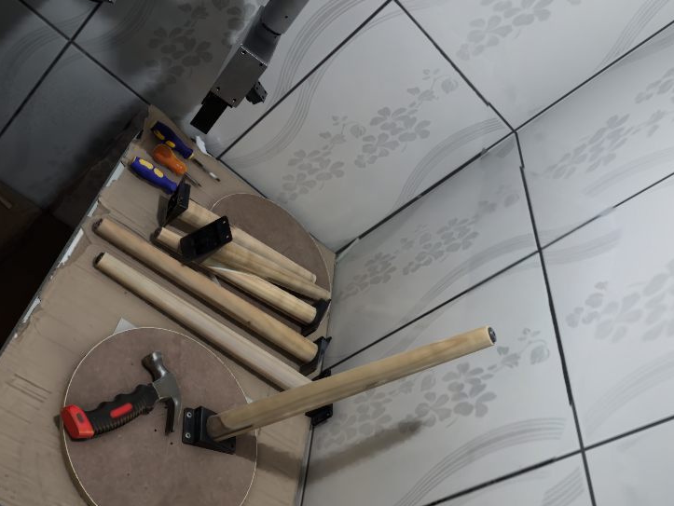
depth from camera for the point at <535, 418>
approximately 73.5cm

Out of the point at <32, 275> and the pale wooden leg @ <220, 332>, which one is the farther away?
the point at <32, 275>

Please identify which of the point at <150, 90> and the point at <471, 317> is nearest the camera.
the point at <471, 317>

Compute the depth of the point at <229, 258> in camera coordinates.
approximately 100.3cm

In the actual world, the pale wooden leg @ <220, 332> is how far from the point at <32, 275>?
approximately 70.0cm

